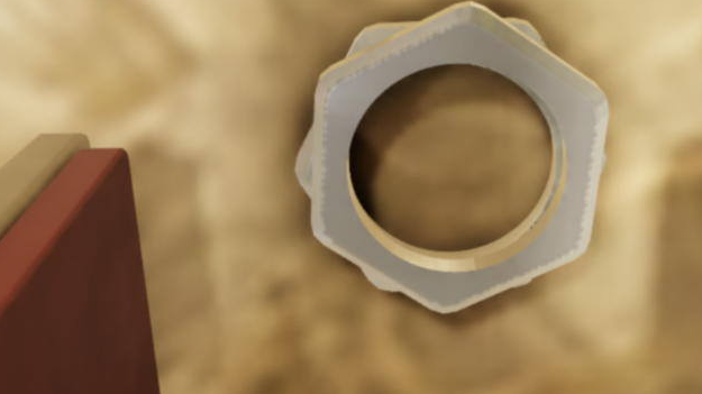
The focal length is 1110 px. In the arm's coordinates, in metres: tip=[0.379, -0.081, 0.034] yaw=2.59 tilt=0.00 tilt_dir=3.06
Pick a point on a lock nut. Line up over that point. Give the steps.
Lock nut: pixel (554, 247)
Going straight down, the gripper lands at: (428, 156)
Offset right in the picture ≈ 0.011 m
Offset up in the picture ≈ -0.006 m
Picture right, in the arm's axes = (cos(yaw), sin(yaw)) = (cos(2.59), sin(2.59)) = (-0.852, 0.524)
Picture up, in the arm's axes = (-sin(yaw), cos(yaw)) = (-0.524, -0.852)
Move = offset right × picture right + offset up × picture up = 0.011 × (-0.852, 0.524) + (-0.006) × (-0.524, -0.852) = (-0.006, 0.011) m
Target = tip + move = (0.379, -0.081) + (-0.006, 0.011) = (0.373, -0.070) m
Distance to move = √((-0.006)² + 0.011²) = 0.013 m
Lined up before the move (within 0.02 m)? 0.013 < 0.02, so yes
